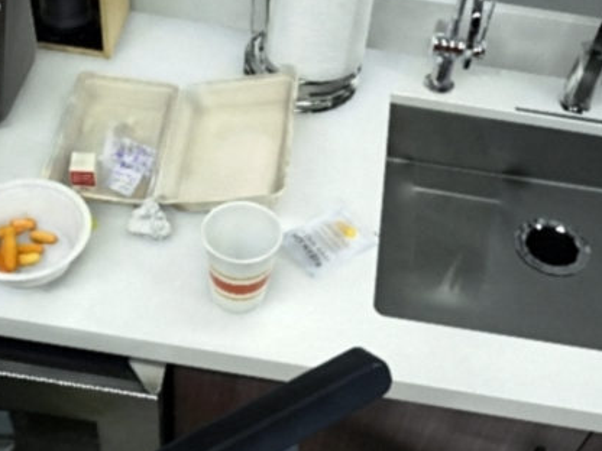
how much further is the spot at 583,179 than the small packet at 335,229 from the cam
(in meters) about 0.28m
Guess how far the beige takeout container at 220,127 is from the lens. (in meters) about 1.24m
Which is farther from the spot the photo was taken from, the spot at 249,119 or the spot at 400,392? the spot at 249,119
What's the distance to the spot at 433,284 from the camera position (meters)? about 1.28m
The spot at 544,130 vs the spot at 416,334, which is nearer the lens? the spot at 416,334
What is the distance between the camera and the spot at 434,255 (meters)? about 1.31m
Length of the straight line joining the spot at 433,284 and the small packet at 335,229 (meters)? about 0.21m
